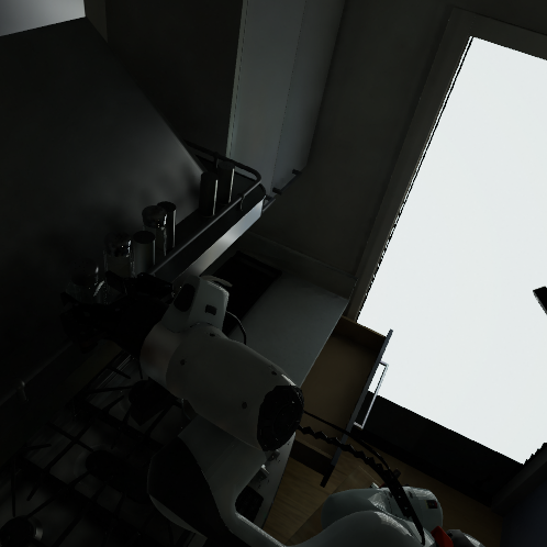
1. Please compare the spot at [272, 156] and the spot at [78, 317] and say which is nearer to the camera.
The spot at [78, 317] is nearer.
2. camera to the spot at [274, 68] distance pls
I'd say 1.16 meters.
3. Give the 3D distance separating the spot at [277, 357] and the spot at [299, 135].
Just about 0.76 meters.
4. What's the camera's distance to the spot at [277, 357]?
Around 1.72 meters.
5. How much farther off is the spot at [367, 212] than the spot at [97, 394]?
About 0.24 meters.
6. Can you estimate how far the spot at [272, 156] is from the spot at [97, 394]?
Around 0.92 meters.
